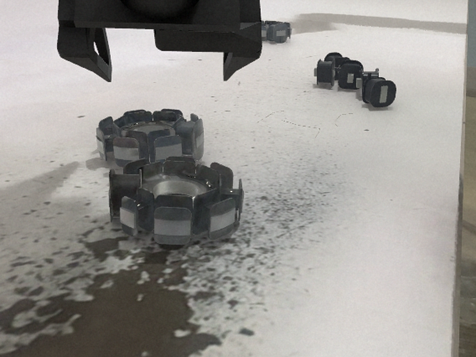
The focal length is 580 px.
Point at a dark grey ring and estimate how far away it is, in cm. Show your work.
Location: (158, 200)
Opposite edges: (109, 200), (243, 200)
Apparent span = 243 - 109 = 134 px
Actual span ≈ 8.2 cm
Distance = focal length × actual span / apparent span = 580 × 8.2 / 134 = 35.5 cm
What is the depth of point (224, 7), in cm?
37.1
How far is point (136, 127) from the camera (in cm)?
47.9
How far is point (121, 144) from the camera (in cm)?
43.6
